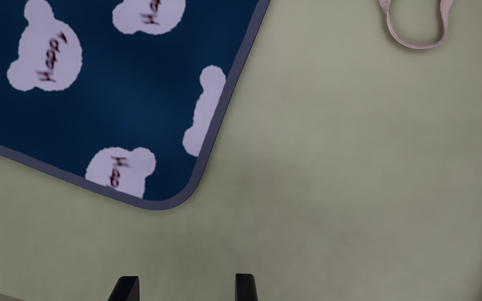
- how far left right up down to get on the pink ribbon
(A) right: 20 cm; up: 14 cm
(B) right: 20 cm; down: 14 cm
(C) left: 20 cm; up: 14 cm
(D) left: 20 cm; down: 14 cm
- (A)
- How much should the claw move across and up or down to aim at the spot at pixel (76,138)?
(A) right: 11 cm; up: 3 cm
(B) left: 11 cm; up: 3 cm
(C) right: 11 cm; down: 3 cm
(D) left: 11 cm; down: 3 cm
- (B)
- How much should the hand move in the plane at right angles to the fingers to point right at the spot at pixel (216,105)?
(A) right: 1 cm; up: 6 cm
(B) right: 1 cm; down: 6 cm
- (A)
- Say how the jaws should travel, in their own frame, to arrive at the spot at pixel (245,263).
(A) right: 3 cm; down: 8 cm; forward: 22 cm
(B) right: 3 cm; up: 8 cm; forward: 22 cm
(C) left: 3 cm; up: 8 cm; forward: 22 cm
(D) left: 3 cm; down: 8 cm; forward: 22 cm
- (A)
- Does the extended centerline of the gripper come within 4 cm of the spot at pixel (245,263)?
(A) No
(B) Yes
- (A)
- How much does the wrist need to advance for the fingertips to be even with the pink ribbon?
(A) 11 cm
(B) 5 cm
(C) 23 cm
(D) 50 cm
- (C)
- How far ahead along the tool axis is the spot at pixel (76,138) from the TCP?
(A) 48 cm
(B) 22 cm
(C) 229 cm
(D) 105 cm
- (B)
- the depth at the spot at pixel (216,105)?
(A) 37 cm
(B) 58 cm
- (A)
